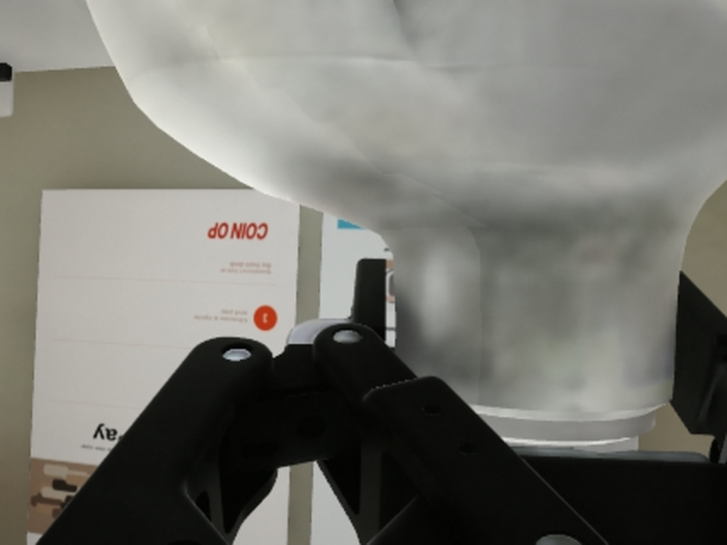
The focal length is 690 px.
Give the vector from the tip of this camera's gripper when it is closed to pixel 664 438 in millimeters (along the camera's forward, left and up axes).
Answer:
(674, -332, -198)

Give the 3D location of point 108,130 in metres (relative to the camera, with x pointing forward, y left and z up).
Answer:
(1.049, 0.393, 0.219)

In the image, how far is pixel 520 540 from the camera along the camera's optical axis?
71 mm

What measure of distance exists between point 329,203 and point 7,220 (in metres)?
1.121

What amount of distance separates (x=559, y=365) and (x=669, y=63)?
0.052m

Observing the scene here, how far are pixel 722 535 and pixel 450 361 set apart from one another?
0.057 metres

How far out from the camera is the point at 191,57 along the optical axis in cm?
10.1

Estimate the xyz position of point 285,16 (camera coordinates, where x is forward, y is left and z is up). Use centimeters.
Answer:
(9.7, 1.1, 3.6)

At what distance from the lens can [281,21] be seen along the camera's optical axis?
98mm

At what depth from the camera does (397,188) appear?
0.109m

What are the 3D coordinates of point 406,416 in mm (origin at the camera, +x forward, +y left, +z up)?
(91, -6, -19)

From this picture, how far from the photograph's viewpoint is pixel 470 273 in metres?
0.126

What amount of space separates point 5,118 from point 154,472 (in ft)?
3.881

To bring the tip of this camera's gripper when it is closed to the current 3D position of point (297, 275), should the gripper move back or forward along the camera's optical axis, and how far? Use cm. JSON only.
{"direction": "forward", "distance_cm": 79.5}

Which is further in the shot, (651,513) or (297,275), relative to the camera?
(297,275)

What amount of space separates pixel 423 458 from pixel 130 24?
0.257 feet

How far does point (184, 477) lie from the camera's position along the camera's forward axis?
87mm

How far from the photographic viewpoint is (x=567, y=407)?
0.122 metres

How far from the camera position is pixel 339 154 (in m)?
0.103

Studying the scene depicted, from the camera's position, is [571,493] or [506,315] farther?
[506,315]

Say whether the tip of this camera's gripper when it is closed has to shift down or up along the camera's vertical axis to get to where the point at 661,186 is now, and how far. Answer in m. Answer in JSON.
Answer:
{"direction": "up", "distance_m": 0.019}

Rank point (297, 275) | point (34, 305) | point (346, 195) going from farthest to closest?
1. point (34, 305)
2. point (297, 275)
3. point (346, 195)

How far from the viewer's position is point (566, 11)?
0.100 meters

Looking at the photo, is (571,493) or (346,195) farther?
(346,195)

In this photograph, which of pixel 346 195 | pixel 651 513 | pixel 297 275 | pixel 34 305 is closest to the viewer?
pixel 651 513

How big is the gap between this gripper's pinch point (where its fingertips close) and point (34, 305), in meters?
1.062
